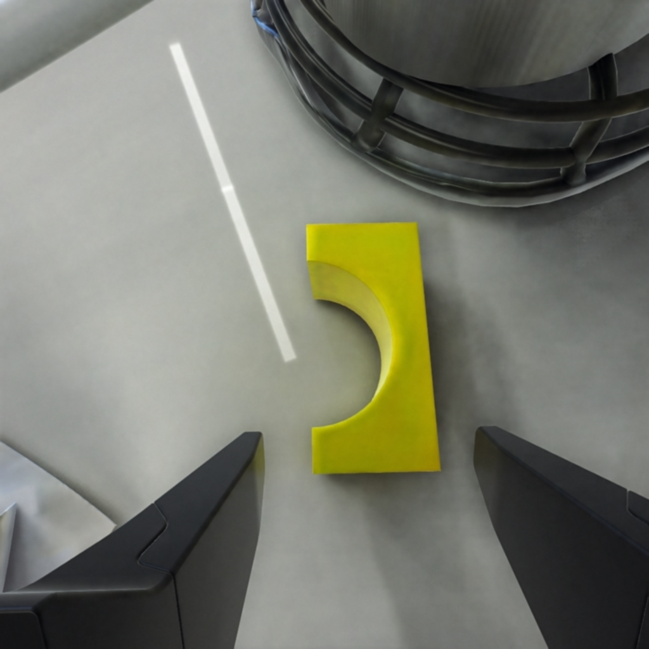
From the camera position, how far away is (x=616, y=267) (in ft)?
0.512

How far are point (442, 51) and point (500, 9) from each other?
0.052 ft

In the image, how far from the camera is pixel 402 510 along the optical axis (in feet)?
0.451

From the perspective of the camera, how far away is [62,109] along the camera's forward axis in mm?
171

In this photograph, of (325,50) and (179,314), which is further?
(325,50)

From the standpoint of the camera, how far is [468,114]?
171 millimetres

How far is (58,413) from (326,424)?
0.079 metres

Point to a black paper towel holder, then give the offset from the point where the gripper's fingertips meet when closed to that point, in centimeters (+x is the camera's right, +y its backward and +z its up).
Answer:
(618,151), offset (7.4, -3.0, 7.8)

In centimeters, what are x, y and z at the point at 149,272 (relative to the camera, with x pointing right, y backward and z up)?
(-5.6, -15.6, 1.6)

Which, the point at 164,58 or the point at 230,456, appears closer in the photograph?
the point at 230,456

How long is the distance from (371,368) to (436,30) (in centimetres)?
8.8

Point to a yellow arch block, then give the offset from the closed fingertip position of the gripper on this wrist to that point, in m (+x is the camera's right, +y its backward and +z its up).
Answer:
(365, 441), offset (-0.001, 0.000, 0.002)

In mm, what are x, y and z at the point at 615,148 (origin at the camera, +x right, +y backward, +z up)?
(83, -140, 50)

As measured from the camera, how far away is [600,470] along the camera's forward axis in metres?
0.140

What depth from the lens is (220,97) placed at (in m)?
0.173

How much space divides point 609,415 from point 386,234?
3.40 inches

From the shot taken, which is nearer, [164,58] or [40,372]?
[40,372]

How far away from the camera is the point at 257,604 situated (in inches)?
5.17

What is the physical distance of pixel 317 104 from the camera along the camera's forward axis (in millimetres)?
158
